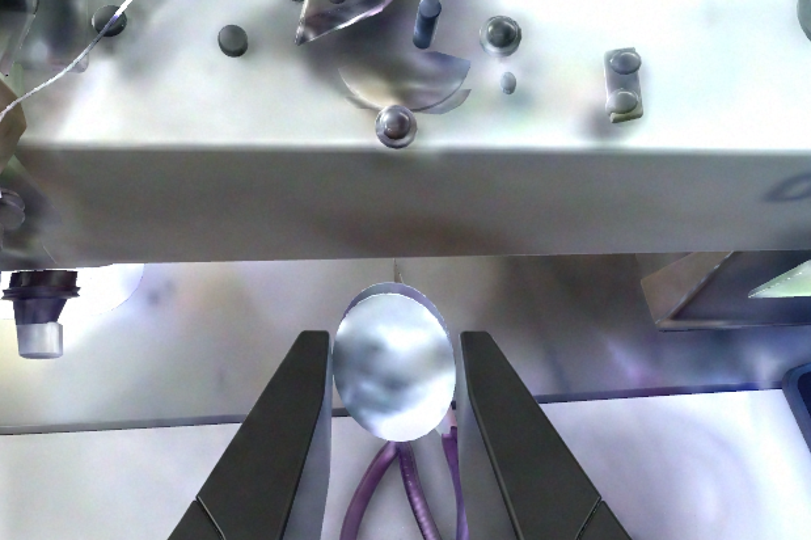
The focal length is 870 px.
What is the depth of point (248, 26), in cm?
24.4
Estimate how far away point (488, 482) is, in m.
0.10
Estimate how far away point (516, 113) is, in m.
0.24
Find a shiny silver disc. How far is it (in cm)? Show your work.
Pixel: (377, 378)
Edge pixels: (379, 283), (406, 441)
Span in pixels = sqrt((406 - 379)^2 + (441 - 283)^2) = 160 px
True span ≈ 2.4 cm
Depth = focal length * true span / span in pixels = 870 * 2.4 / 160 = 13.1 cm
